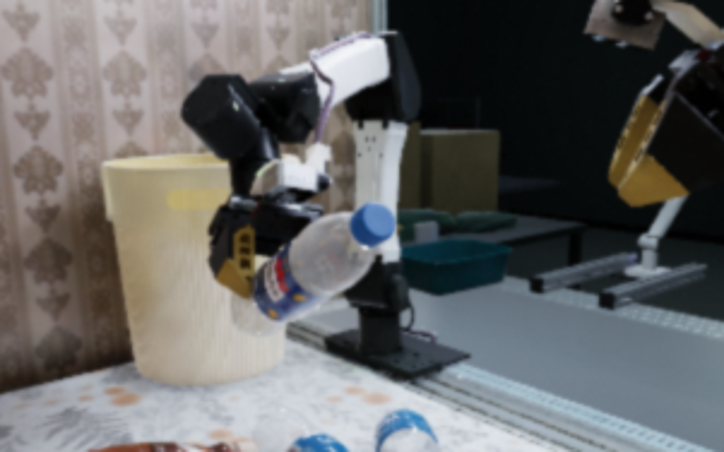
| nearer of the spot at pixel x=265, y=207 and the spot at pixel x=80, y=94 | spot at pixel x=265, y=207 |
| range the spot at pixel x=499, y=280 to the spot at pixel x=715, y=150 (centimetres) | 108.6 |
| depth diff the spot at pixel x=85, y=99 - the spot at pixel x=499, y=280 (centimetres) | -44.0 |
